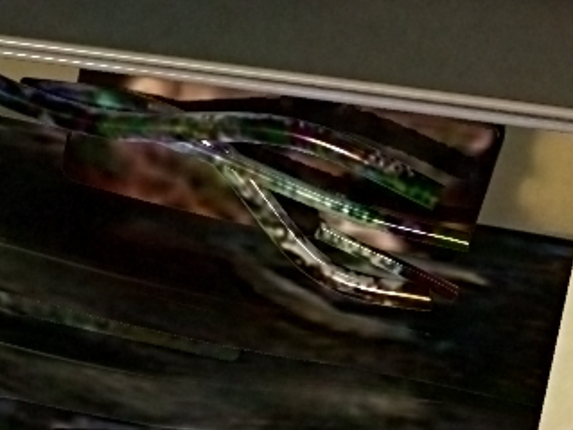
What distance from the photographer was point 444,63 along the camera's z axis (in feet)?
1.47

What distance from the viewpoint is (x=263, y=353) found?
1.660 ft

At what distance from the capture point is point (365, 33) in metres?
0.45

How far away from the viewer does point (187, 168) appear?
47.6cm

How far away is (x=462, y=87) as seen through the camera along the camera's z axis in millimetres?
443

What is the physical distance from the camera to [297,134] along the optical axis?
446 mm

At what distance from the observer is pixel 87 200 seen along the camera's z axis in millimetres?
496

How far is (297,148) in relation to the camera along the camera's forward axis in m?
0.45

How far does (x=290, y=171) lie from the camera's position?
0.47 meters

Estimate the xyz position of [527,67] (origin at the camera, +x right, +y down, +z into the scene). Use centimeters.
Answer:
(4.9, -3.0, 45.0)
